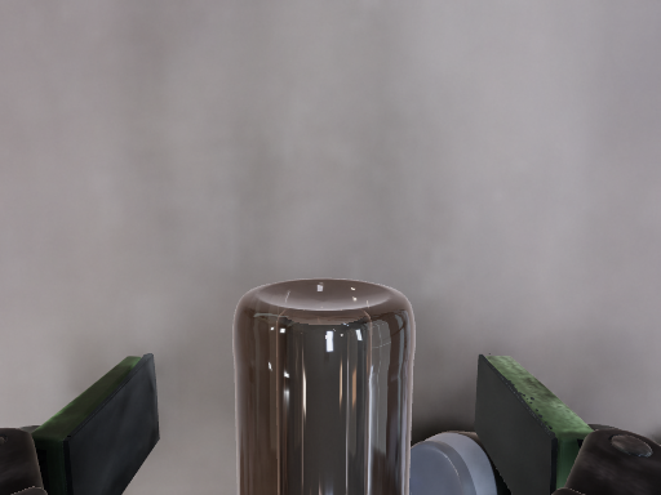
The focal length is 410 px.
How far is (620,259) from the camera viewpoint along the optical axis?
0.474 ft

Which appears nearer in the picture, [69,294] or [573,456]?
[573,456]

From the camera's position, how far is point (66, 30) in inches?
5.32

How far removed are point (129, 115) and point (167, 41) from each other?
0.03 m

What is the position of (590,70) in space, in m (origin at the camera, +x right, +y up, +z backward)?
(0.087, 0.059, -0.137)

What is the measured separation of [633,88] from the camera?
0.450ft

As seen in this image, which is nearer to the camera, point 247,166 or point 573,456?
point 573,456

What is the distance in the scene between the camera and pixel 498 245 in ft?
0.47

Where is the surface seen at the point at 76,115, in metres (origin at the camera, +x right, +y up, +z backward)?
(-0.086, 0.045, -0.138)

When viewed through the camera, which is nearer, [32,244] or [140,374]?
[140,374]

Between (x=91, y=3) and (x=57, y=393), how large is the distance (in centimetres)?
13.7

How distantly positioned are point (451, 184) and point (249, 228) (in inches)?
2.82

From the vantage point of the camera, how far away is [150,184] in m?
0.14

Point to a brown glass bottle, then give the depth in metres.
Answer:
[355, 405], 0.097 metres

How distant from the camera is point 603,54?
0.446 feet

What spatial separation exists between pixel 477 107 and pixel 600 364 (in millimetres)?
103

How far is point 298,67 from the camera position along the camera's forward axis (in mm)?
137

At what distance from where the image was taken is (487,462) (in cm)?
11.3
